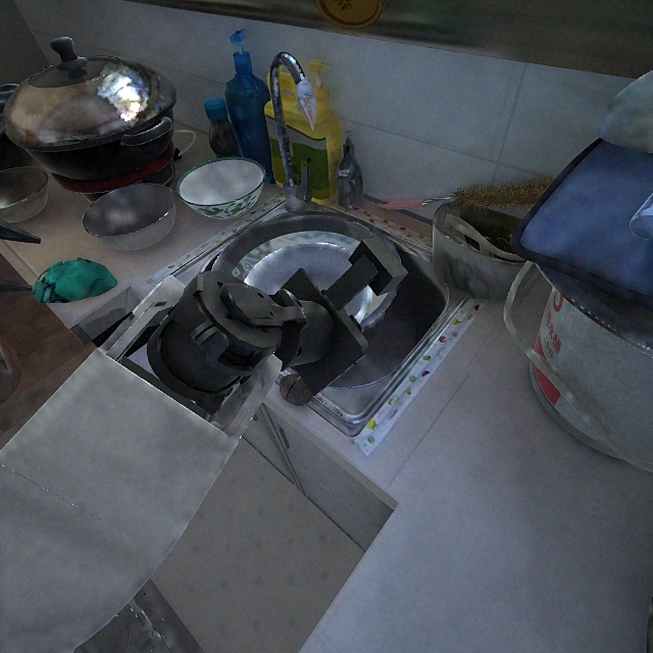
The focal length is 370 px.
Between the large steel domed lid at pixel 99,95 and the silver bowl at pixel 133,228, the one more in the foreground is the large steel domed lid.
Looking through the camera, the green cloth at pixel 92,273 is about 0.709 metres away.
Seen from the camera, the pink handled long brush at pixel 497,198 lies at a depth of 0.566 metres.
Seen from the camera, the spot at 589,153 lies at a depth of 0.330 metres.
